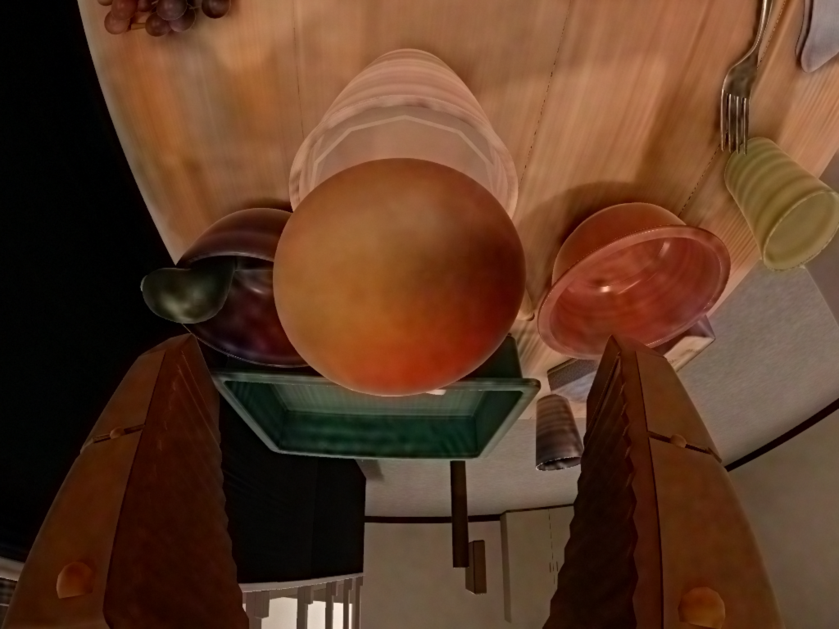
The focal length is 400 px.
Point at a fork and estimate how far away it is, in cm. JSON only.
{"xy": [746, 72], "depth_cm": 16.4}
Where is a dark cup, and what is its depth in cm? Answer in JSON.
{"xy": [562, 436], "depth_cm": 50.5}
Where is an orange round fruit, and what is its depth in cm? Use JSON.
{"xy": [424, 279], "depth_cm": 8.7}
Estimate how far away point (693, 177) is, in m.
0.245
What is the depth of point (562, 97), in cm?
20.8
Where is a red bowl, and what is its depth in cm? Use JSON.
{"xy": [610, 282], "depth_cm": 33.8}
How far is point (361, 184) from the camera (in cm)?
9.3
